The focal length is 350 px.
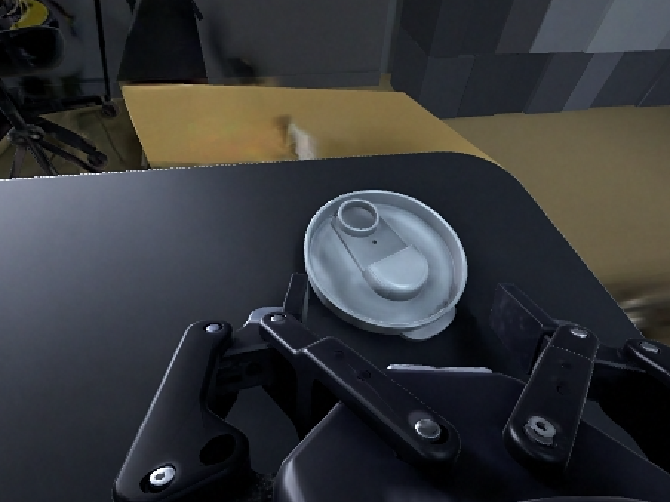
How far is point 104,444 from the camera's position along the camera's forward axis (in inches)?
5.21

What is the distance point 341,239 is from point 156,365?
0.354 feet

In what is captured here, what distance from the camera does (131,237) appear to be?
0.667 feet

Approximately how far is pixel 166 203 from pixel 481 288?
19.7cm

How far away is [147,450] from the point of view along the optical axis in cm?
6.6

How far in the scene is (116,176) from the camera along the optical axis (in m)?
0.238

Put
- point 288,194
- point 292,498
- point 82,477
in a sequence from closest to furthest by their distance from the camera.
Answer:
1. point 292,498
2. point 82,477
3. point 288,194

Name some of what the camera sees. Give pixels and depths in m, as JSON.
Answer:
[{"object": "flask lid", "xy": [377, 273], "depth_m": 0.172}]

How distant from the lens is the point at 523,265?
0.204 meters

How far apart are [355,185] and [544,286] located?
132 millimetres

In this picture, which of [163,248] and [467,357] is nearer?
[467,357]

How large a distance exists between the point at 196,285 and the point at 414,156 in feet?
0.606

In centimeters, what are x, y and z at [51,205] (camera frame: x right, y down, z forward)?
(-17.6, -2.8, 21.8)

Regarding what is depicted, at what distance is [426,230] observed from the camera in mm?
205

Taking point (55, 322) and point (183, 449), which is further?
point (55, 322)

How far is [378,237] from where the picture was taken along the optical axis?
19.3cm

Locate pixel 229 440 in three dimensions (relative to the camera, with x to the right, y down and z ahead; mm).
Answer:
(-22, 39, 70)

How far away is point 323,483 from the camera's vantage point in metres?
0.064
